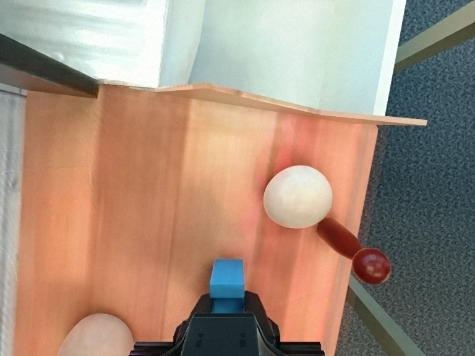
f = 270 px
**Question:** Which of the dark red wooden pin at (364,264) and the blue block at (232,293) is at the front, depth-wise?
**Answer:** dark red wooden pin

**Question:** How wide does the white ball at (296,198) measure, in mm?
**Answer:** 40

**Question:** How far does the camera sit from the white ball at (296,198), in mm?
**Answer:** 152

